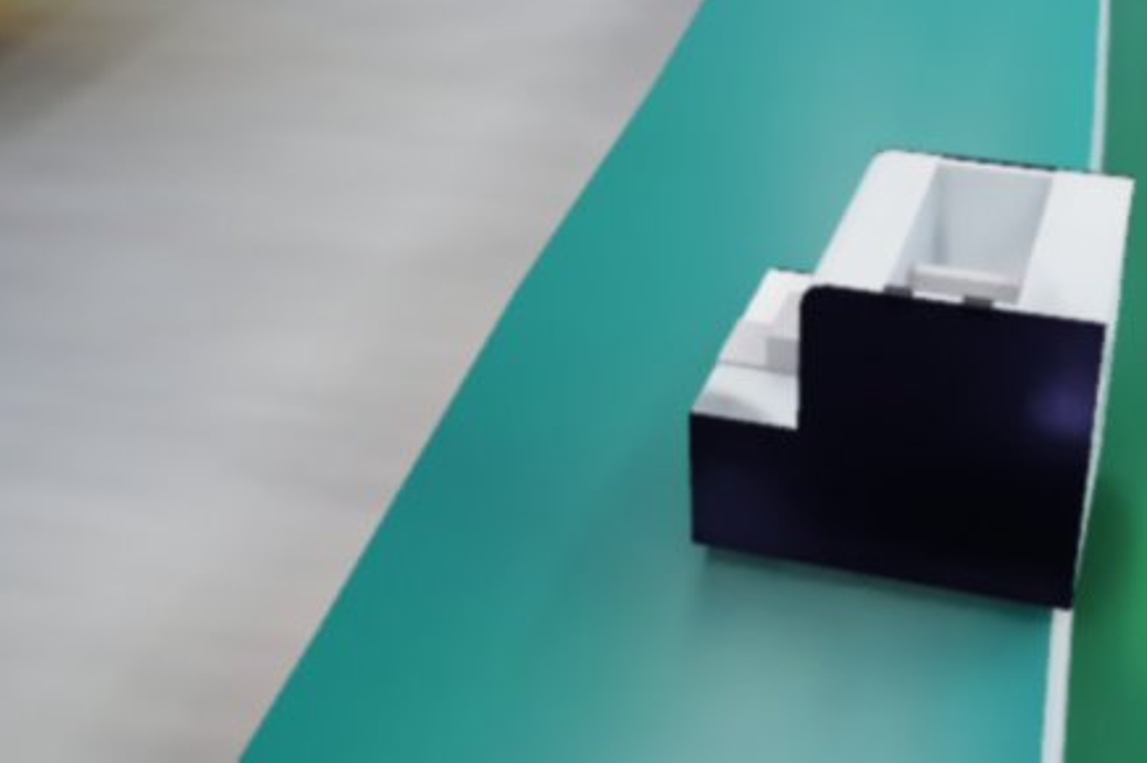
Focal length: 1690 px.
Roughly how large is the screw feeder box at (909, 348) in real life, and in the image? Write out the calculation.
Physical size: about 19.4 cm
Opposite edges: (869, 575), (944, 155)
Size in pixels = sqrt((944 - 869)^2 + (575 - 155)^2) = 427 px
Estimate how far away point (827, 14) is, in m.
1.368
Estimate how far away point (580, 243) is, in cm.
103.7
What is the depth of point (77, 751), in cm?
169.3
